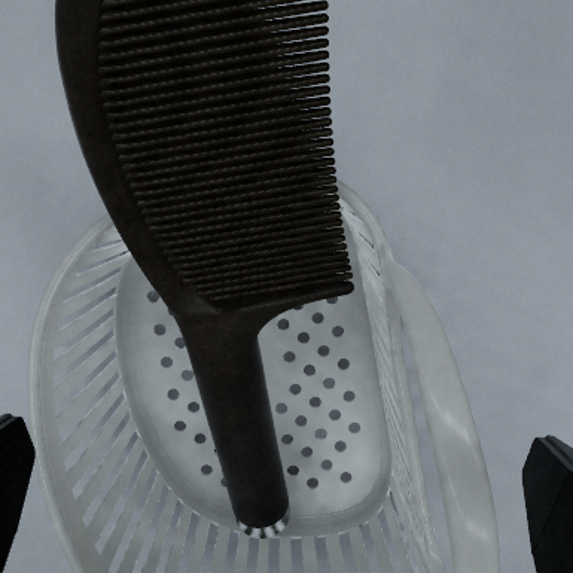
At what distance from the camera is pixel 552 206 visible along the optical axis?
296 millimetres

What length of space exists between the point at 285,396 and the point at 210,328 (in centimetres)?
9.1

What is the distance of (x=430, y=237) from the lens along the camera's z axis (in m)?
0.297

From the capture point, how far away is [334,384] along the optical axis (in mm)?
306

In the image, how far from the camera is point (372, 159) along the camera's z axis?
0.960 ft

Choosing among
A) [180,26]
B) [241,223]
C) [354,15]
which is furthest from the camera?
[354,15]

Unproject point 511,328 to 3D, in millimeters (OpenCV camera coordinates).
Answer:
(76, 14, 303)

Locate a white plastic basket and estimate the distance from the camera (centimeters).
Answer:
(368, 374), 30.3 centimeters

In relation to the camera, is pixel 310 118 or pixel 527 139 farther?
pixel 527 139

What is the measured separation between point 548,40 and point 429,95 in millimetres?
41

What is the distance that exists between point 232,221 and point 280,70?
3.9 cm

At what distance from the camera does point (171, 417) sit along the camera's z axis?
0.998 feet

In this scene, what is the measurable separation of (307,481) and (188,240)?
0.461ft

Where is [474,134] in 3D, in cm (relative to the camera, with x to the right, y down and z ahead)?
(6.1, -5.0, 29.1)

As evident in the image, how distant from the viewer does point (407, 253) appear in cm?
29.8

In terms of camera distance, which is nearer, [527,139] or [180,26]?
[180,26]

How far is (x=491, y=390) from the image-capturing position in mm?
307

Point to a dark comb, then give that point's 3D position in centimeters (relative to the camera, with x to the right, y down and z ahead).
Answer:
[228, 215], at (-1.3, -1.6, 19.6)

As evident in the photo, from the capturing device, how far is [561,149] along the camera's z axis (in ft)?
0.960
